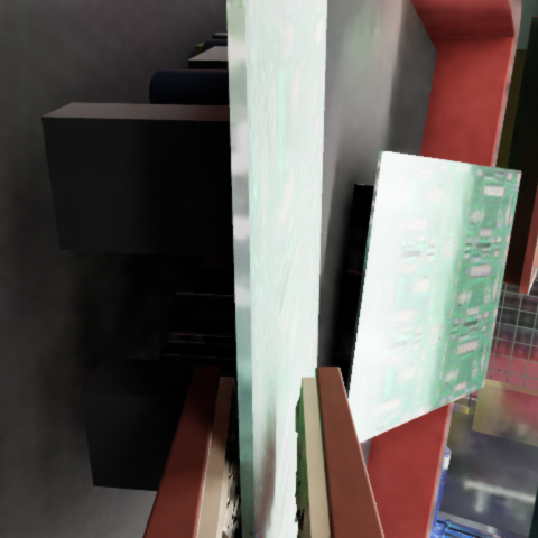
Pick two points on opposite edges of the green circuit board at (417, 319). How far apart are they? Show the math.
True size ≈ 13.1 cm
Edges: (403, 423), (440, 159)
Size in the image = √((440 - 403)² + (423 - 159)²) = 267 px
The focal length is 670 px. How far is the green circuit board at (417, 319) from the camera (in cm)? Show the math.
Depth = focal length × true size / size in the image = 670 × 13.1 / 267 = 32.9 cm
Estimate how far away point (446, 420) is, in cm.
42.4
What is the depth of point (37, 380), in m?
0.13
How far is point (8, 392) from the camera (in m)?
0.13
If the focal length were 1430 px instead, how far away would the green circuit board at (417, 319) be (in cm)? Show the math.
Depth = focal length × true size / size in the image = 1430 × 13.1 / 267 = 70.2 cm
